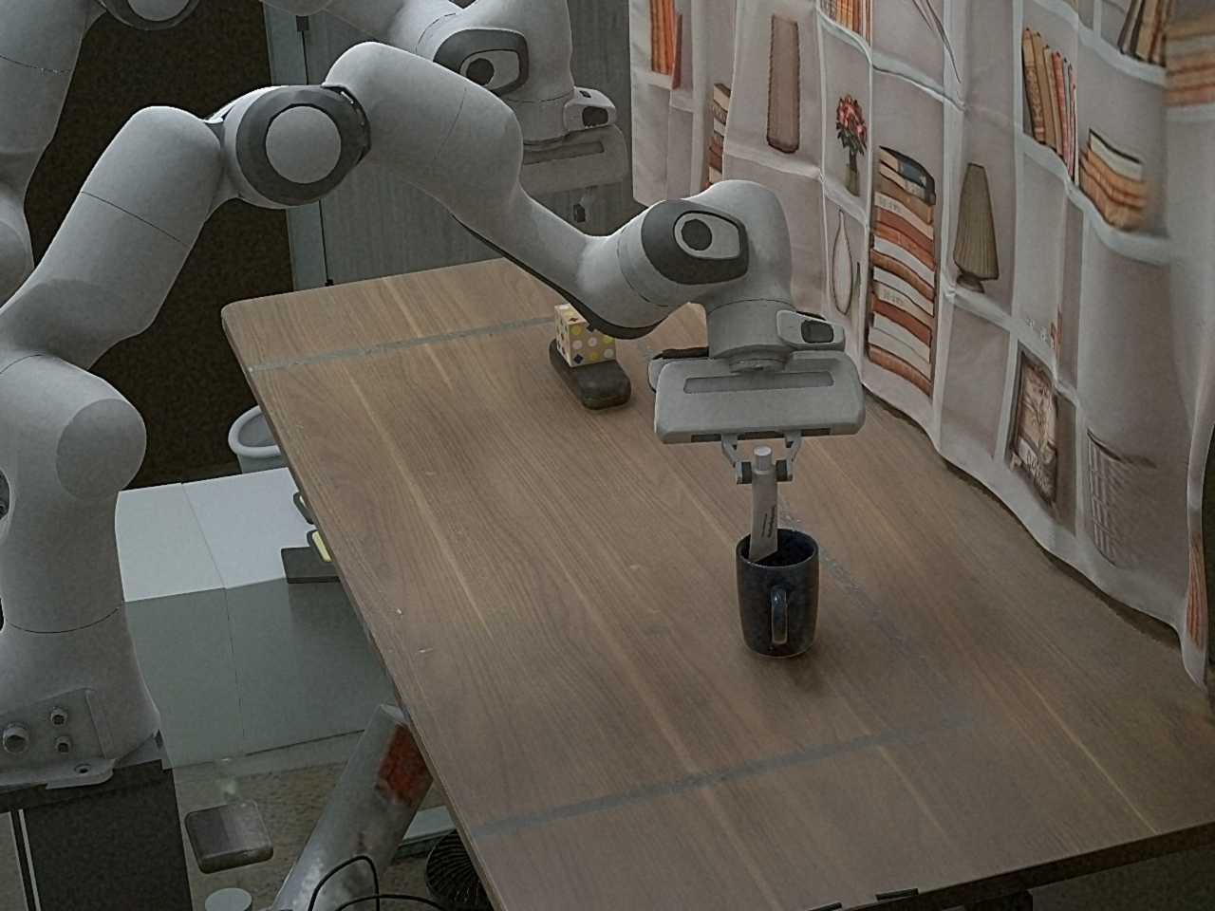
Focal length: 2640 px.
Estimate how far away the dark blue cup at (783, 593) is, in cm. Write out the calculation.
Physical size ≈ 7.9 cm
Edge pixels: (737, 593), (819, 593)
Apparent size = 819 - 737 = 82 px
Distance = focal length · physical size / apparent size = 2640 · 7.9 / 82 = 254.3 cm
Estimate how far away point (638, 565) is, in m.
2.755
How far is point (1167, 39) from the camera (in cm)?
226.0
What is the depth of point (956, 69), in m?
2.727
